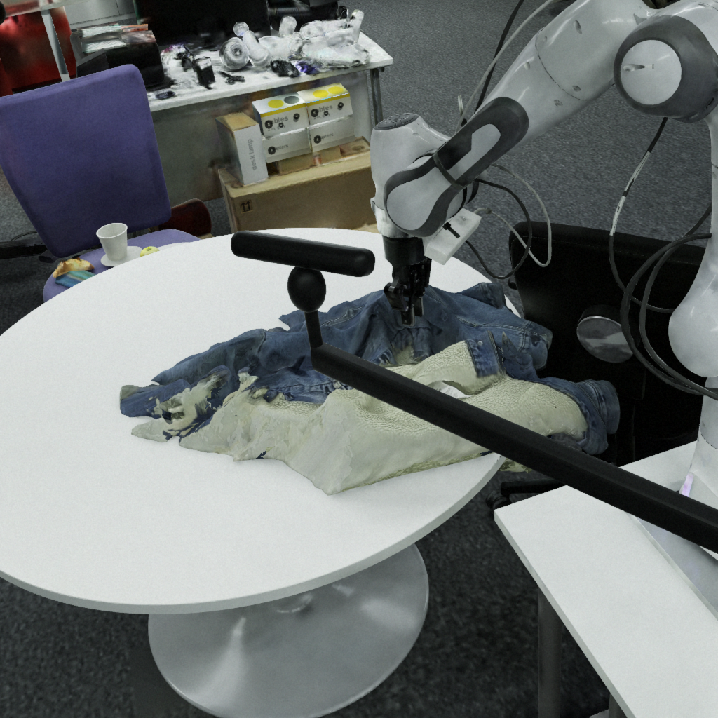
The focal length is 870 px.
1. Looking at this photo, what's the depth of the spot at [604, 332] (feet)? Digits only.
5.4
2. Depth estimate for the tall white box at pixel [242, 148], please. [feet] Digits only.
10.8
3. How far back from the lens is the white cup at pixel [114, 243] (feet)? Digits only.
8.5
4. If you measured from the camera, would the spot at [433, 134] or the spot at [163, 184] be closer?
spot at [433, 134]
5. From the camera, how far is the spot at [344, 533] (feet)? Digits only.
4.6
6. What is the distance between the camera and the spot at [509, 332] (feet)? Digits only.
5.4
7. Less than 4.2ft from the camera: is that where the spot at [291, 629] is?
No.
